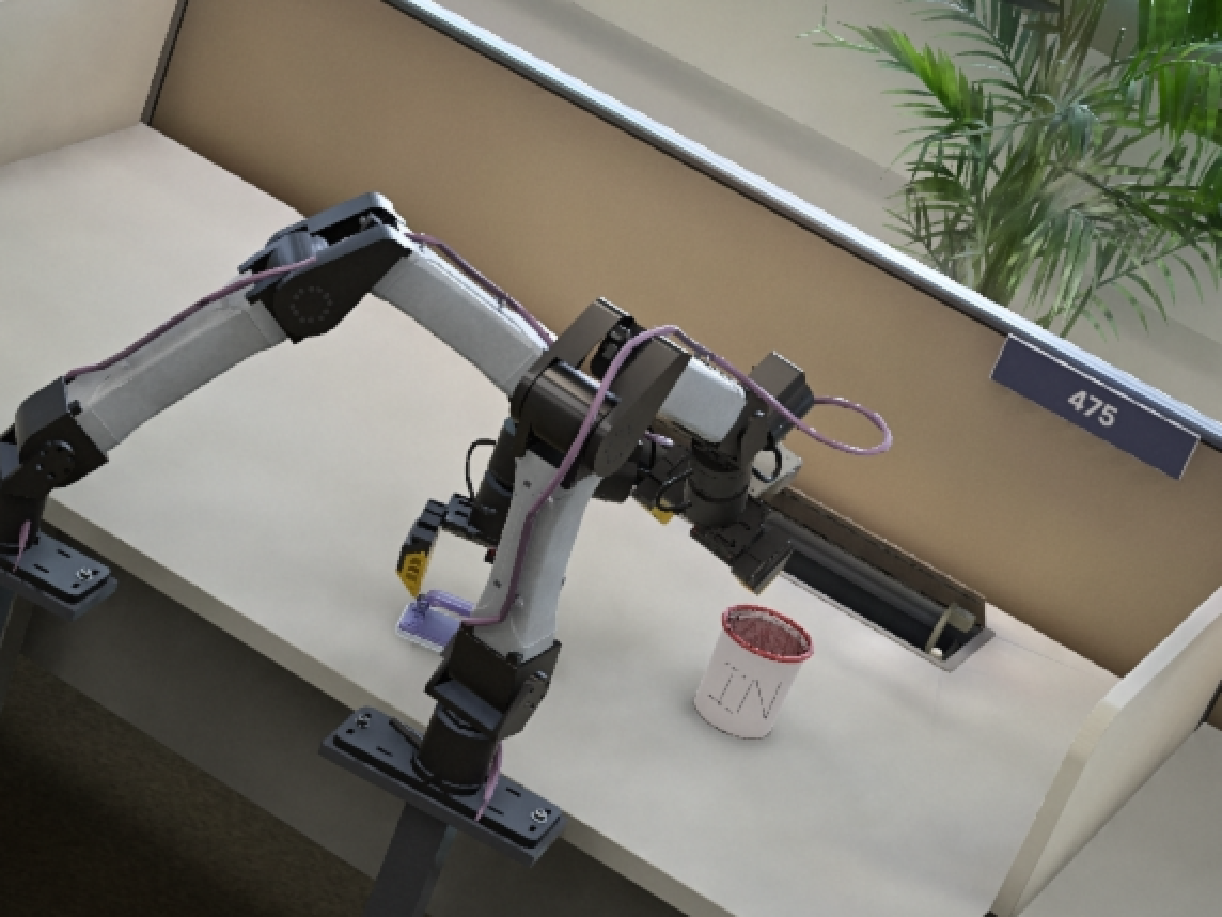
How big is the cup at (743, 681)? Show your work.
Real span ≈ 12.7 cm
Edge pixels: (719, 730), (778, 613)
Span in pixels = sqrt((778 - 719)^2 + (730 - 613)^2) = 131 px
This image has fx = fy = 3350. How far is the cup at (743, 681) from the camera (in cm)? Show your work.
Depth = focal length * real span / span in pixels = 3350 * 12.7 / 131 = 324.8 cm
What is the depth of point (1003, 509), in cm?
357.6
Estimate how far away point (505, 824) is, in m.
2.840
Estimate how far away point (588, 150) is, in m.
3.698
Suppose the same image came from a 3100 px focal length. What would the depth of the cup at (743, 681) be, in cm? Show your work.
Depth = focal length * real span / span in pixels = 3100 * 12.7 / 131 = 300.5 cm
